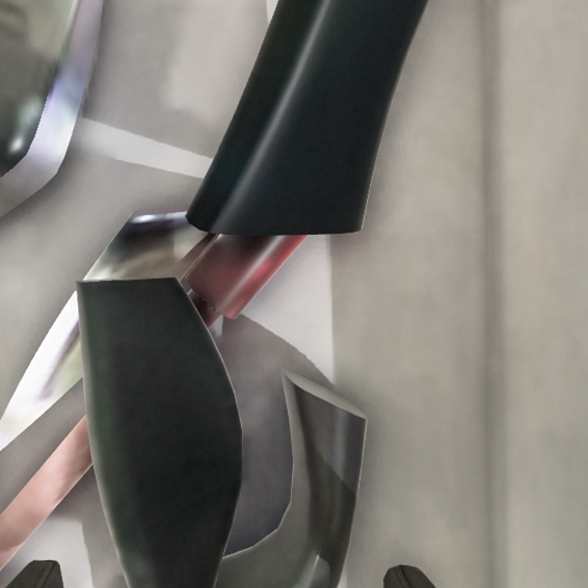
### vertical offset of the thin red rod at (57, 481) from the tool axis in the gripper's own frame, in cm? Answer in JSON. Count down as positive.
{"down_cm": -0.4}

### Measure the sideways offset of the thin red rod at (57, 481) from the jaws. Measure in cm. Answer in JSON. Count right as positive.
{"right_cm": -3.5}

### What's the planar correction from the current tool axis to the spot at pixel (512, 77), in cm? Answer in JSON. Use signs: + is right and down.
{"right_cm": 5.2, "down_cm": -8.1}

### fingertips to the spot at pixel (298, 332), full move in tool frame pls
Measure in cm. Answer in JSON. Count right and down and forward as positive.
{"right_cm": 1.5, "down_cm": -3.2, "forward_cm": 3.4}

